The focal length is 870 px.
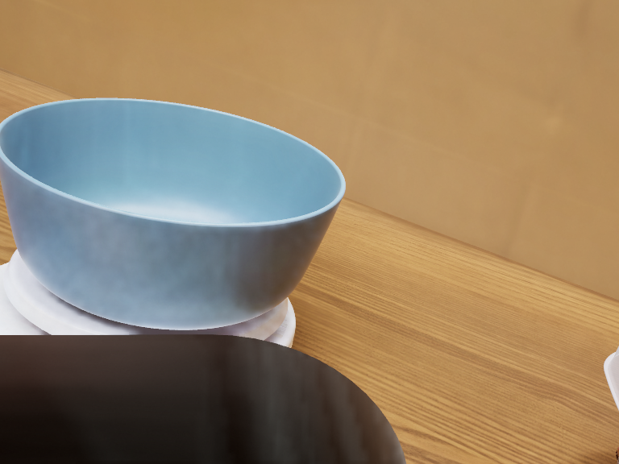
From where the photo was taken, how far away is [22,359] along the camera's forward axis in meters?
0.023

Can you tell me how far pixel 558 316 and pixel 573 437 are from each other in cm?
14.3

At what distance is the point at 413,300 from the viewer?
56.5 cm

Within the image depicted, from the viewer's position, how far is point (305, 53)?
0.699 m

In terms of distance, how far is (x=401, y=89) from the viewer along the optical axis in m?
0.667

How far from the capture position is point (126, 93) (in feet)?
2.618

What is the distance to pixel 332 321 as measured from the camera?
0.519m

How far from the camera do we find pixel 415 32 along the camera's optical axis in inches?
25.58

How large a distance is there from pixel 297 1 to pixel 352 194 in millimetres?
161

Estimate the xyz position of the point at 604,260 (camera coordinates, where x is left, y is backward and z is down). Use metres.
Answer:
(-0.215, -0.626, 0.021)

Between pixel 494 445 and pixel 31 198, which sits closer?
pixel 31 198

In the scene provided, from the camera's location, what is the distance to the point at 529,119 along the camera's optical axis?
0.626 meters

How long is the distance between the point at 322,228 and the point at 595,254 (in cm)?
30.5

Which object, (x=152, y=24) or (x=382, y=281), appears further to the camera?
(x=152, y=24)

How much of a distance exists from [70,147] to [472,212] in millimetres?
323

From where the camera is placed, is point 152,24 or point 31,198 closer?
point 31,198

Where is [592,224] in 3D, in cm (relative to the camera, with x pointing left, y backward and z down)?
(-20.5, -62.4, -0.6)
